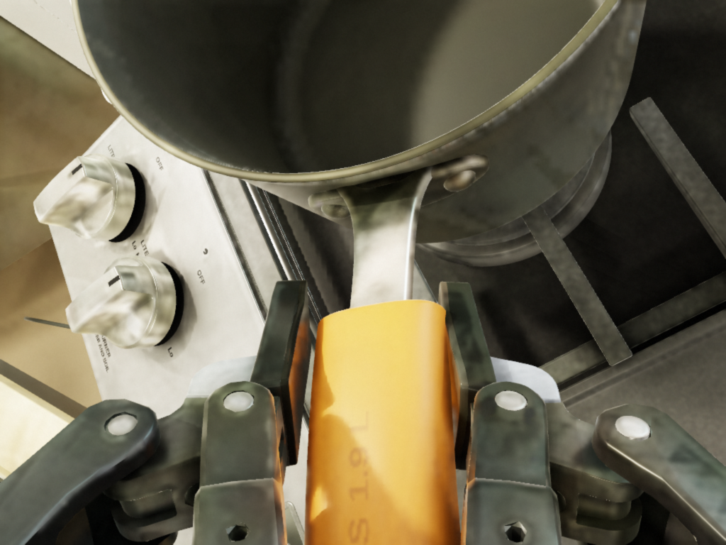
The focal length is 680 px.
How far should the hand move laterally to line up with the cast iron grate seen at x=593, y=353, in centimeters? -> 9.7 to the right
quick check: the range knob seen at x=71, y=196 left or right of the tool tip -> left
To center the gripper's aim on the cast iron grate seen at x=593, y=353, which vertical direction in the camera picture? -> down
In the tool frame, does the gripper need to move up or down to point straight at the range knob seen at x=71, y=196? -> down
